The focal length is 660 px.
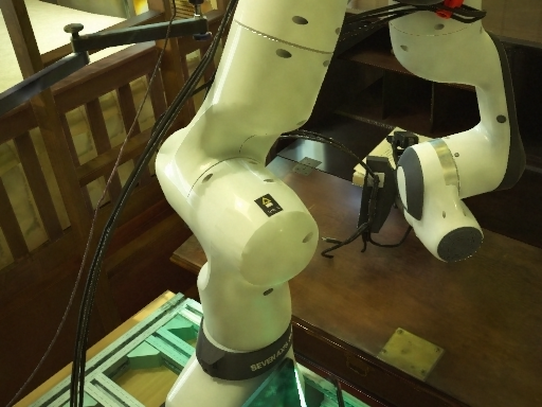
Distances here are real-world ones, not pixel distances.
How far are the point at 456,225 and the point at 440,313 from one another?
182mm

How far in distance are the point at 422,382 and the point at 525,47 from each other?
643 mm

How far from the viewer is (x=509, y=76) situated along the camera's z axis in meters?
0.859

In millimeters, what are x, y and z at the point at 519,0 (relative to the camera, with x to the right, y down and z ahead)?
(515, -421, 1363)

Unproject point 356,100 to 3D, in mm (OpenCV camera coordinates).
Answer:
(207, -251, 1600)

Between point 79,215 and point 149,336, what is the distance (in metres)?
0.625

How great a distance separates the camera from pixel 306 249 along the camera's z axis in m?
0.668

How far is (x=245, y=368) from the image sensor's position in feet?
2.696

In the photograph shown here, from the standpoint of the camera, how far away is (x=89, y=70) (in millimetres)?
1603

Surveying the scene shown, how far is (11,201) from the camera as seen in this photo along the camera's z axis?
5.192ft

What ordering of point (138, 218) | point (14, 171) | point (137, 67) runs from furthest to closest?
point (138, 218) > point (137, 67) > point (14, 171)

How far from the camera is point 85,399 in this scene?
972 mm

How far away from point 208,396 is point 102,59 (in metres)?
1.076

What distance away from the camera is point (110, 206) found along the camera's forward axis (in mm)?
1788

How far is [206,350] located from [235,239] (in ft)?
0.783

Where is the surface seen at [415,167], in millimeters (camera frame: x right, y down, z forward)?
(207, -51, 944)

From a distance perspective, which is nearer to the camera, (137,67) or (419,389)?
(419,389)

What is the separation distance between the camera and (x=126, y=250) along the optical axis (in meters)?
1.798

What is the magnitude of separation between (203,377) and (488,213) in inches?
25.08

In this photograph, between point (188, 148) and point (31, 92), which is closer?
point (188, 148)

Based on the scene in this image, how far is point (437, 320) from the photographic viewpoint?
1041mm

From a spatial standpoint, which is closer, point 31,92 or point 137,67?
point 31,92

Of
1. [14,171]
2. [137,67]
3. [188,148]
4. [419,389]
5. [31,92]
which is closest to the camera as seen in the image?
[188,148]
